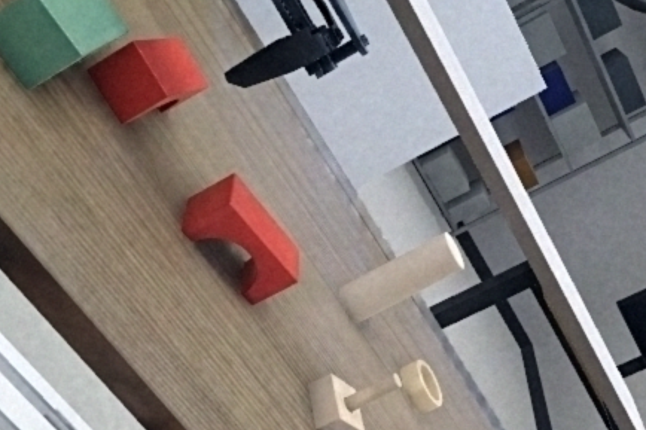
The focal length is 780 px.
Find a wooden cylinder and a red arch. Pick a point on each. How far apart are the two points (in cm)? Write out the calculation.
Wooden cylinder: at (411, 271), depth ≈ 55.8 cm
Red arch: at (258, 226), depth ≈ 40.9 cm
Gap across the image ≈ 7.7 cm
Depth gap = 55.8 - 40.9 = 14.9 cm
Distance = sqrt(gap across the image^2 + depth gap^2) = sqrt(7.7^2 + 14.9^2) = 16.8 cm
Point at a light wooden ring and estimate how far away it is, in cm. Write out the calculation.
Location: (426, 395)
Edges: (409, 363), (432, 408)
Size in pixels = sqrt((432 - 409)^2 + (408 - 363)^2) = 51 px
Physical size ≈ 4.1 cm
Distance from the camera = focal length * physical size / size in pixels = 780 * 4.1 / 51 = 62.7 cm
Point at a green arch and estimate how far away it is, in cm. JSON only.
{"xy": [55, 39], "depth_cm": 31.9}
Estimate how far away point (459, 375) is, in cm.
79.9
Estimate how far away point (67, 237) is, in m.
0.311
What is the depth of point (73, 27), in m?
0.326
